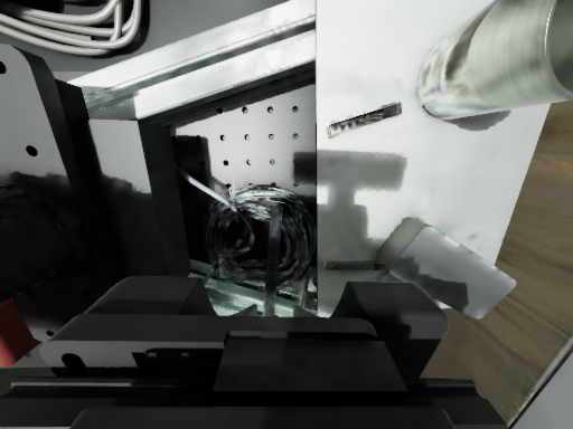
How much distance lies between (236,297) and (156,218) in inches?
4.82

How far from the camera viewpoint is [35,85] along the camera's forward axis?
95 millimetres

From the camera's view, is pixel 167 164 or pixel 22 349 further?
pixel 22 349

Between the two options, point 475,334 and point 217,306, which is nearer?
point 217,306

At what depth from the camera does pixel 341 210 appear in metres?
0.169

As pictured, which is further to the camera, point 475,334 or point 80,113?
point 475,334

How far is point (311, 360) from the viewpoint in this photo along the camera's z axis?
1.21 inches

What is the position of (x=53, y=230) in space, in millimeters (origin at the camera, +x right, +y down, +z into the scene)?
(-137, 9, 107)

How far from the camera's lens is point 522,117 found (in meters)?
0.156

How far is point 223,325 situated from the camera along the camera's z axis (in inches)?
1.33

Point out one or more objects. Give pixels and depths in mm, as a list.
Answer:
- grey rectangular block [451,276]: 167 mm
- cable coil [55,20]: 159 mm
- black strap [270,278]: 204 mm

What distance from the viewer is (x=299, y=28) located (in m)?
0.140

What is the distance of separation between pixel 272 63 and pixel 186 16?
11.1 cm

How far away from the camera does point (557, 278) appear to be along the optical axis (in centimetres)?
34.1

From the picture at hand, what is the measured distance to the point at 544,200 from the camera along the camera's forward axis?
36.2 cm

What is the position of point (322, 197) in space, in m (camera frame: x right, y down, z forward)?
(0.032, -0.015, 0.163)

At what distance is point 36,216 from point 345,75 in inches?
8.37

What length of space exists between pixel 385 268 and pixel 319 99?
0.569 feet
